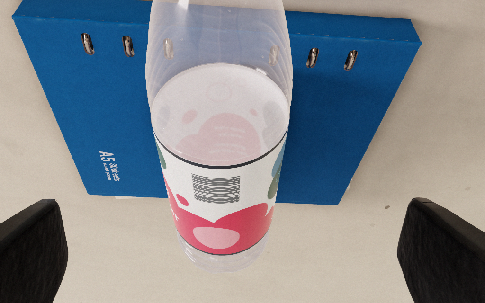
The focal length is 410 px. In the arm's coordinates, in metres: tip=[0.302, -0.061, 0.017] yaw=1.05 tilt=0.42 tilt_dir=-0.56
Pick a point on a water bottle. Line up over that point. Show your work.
Water bottle: at (209, 74)
Going straight down, the gripper lands at: (235, 128)
Offset right in the picture ~ -0.010 m
Offset up in the picture ~ 0.023 m
Picture right, in the arm's axes = (cos(yaw), sin(yaw)) = (cos(1.05), sin(1.05)) = (0.498, 0.867)
Picture up, in the arm's axes = (-sin(yaw), cos(yaw)) = (-0.867, 0.498)
Move = offset right * picture right + offset up * picture up = -0.010 * (0.498, 0.867) + 0.023 * (-0.867, 0.498) = (-0.025, 0.003) m
Target = tip + move = (0.302, -0.061) + (-0.025, 0.003) = (0.277, -0.058) m
Distance to move = sqrt((-0.025)**2 + 0.003**2) = 0.025 m
Lined up before moving (within 0.02 m)? 0.025 >= 0.02, so no
